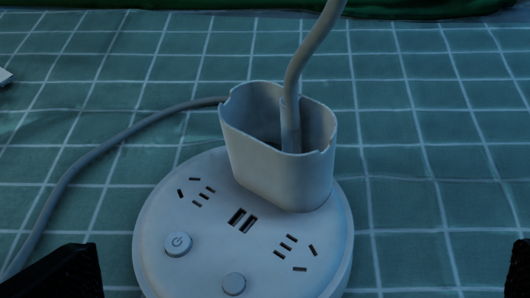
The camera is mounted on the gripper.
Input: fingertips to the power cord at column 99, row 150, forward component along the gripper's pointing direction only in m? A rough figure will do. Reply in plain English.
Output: Something like 0.23m.
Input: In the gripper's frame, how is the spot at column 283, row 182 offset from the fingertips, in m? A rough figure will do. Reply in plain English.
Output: It's 0.01m left, 0.04m down and 0.13m forward in the gripper's frame.
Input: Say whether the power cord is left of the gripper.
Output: Yes
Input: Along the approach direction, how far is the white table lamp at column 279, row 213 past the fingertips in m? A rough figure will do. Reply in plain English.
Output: Something like 0.15m.
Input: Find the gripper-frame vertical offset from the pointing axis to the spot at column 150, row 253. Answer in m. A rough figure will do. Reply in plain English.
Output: The up/down offset of the spot at column 150, row 253 from the tool axis, in the tool frame, is 0.08m down.
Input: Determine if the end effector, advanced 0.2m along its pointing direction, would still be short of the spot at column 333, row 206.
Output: No
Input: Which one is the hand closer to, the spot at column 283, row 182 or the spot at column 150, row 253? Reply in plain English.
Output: I'd say the spot at column 283, row 182.
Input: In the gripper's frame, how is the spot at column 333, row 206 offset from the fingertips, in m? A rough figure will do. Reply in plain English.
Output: In the gripper's own frame, the offset from the fingertips to the spot at column 333, row 206 is 0.02m right, 0.06m down and 0.15m forward.
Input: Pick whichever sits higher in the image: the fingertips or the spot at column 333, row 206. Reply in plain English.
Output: In the image, the spot at column 333, row 206 appears higher than the fingertips.
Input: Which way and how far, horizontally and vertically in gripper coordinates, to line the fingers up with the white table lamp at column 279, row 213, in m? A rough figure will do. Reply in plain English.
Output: Move 0.01m left and 0.07m down.
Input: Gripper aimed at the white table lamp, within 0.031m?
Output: No
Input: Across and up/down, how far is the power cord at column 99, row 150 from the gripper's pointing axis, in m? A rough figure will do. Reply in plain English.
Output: Move 0.15m left and 0.06m down.
